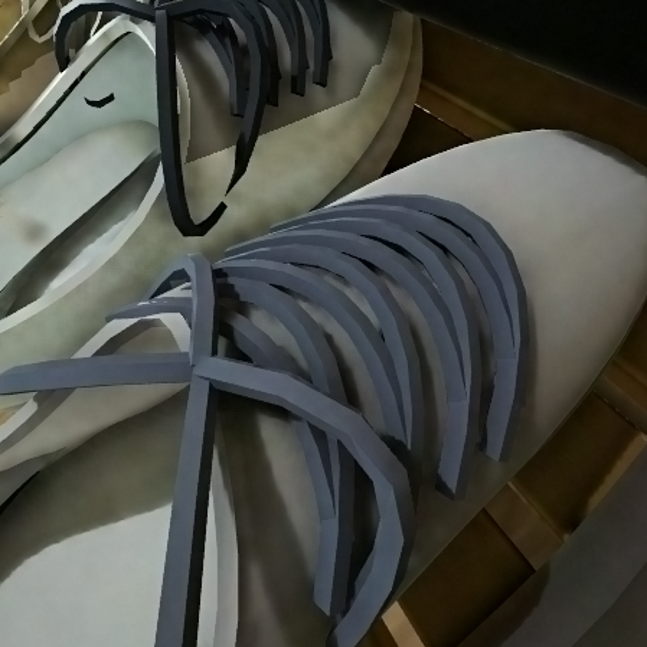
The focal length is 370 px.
Q: For this image, determine the depth of the spot at 621,248.
A: 7.1 cm.
Q: Who is nearer to the camera, the spot at 28,254 or the spot at 294,177?
A: The spot at 294,177.
Q: What depth would a depth sensor at the camera report for the spot at 30,267?
A: 13.6 cm.
Q: What is the distance between the camera and the spot at 483,569?
A: 10.5 cm.
